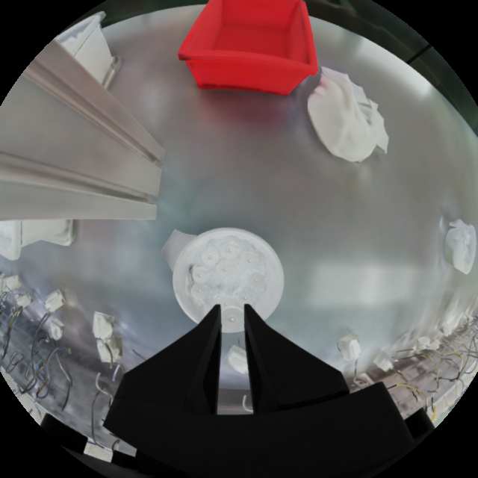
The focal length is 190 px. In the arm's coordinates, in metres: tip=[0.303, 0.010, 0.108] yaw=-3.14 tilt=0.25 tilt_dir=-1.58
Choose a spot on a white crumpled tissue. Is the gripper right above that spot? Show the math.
White crumpled tissue: at (357, 127)
Spot straight below the gripper: (232, 279)
Error right in the image ≈ 0.127 m
Error up in the image ≈ 0.154 m
Image right, in the arm's axes = (cos(yaw), sin(yaw)) = (cos(-3.14), sin(-3.14)) = (-1.000, -0.002)
Image up, in the arm's axes = (-sin(yaw), cos(yaw)) = (0.002, -1.000)
Move = error right × image right + error up × image up = 0.127 × (-1.000, -0.002) + 0.154 × (0.002, -1.000) = (-0.127, -0.154) m
Target = tip + move = (0.303, 0.010) + (-0.127, -0.154) = (0.176, -0.144) m
Distance to move = √((-0.127)² + (-0.154)²) = 0.200 m
Lined up (within 0.02 m)? 0.200 ≥ 0.02, so no
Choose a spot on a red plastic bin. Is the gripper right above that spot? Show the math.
Red plastic bin: at (219, 46)
Spot straight below the gripper: (232, 279)
Error right in the image ≈ -0.019 m
Error up in the image ≈ 0.320 m
Image right, in the arm's axes = (cos(yaw), sin(yaw)) = (cos(-3.14), sin(-3.14)) = (-1.000, -0.002)
Image up, in the arm's axes = (-sin(yaw), cos(yaw)) = (0.002, -1.000)
Move = error right × image right + error up × image up = -0.019 × (-1.000, -0.002) + 0.320 × (0.002, -1.000) = (0.020, -0.320) m
Target = tip + move = (0.303, 0.010) + (0.020, -0.320) = (0.323, -0.310) m
Distance to move = √(0.020² + (-0.320)²) = 0.321 m
Lined up (within 0.02 m)? 0.321 ≥ 0.02, so no
